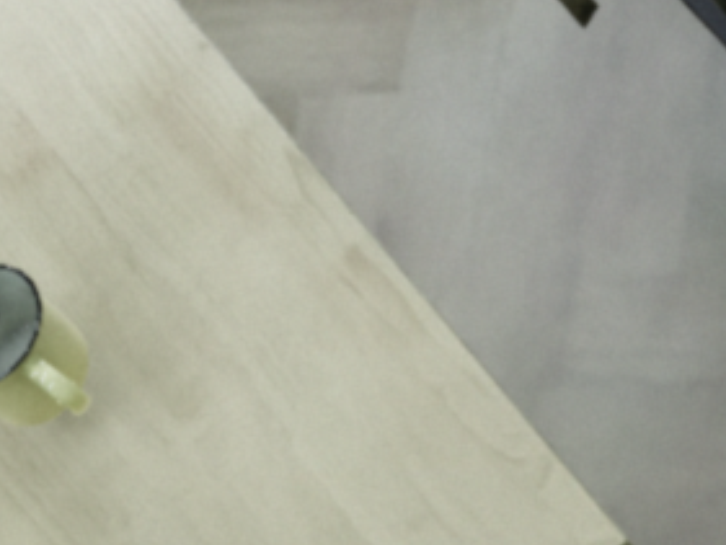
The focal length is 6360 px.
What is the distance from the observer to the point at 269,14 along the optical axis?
5480 millimetres

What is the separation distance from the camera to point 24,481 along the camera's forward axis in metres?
4.54

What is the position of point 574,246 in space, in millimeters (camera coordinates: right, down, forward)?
(175, -21, 5253)

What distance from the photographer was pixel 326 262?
4.50m

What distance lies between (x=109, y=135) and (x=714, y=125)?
776 mm

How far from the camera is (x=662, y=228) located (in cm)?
522.3

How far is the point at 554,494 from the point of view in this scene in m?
4.34

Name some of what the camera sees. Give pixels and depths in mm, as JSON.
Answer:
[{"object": "yellow mug", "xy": [34, 349], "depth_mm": 4432}]

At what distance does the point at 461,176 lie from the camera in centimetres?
532.8

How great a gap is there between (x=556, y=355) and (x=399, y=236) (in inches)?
7.77

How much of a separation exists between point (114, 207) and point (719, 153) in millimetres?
788

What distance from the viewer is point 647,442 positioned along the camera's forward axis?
5.15m

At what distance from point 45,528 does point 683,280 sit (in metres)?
0.85

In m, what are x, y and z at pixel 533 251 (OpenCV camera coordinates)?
(0.141, -0.017, 5.268)

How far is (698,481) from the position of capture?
5113 millimetres
